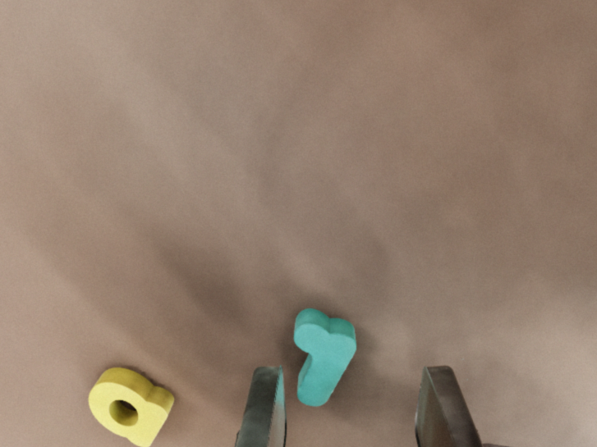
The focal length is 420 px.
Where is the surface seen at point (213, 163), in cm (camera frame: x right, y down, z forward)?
(-2.1, -1.4, 10.0)

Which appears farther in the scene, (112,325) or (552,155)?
(112,325)

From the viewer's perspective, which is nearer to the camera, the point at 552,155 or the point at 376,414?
the point at 552,155

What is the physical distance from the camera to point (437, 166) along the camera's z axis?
97 mm

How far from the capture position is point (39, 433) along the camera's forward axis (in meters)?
0.137

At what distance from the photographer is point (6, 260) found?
4.42 inches

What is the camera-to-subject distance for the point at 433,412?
8.3 cm

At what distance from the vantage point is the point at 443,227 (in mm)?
101

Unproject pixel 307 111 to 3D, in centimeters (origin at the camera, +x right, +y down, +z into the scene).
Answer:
(0.2, -2.6, 9.5)

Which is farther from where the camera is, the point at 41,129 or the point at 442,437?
the point at 41,129

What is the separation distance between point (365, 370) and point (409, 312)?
0.87 inches

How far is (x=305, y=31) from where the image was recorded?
0.089 meters

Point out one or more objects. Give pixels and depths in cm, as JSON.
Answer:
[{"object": "yellow letter", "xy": [117, 421], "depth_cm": 11.9}, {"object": "teal letter", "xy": [328, 339], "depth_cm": 10.3}]

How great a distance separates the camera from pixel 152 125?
0.097 meters

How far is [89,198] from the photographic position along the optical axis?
104mm

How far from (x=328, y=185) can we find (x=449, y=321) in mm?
51

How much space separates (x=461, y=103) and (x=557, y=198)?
0.038m

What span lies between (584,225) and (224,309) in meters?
0.102
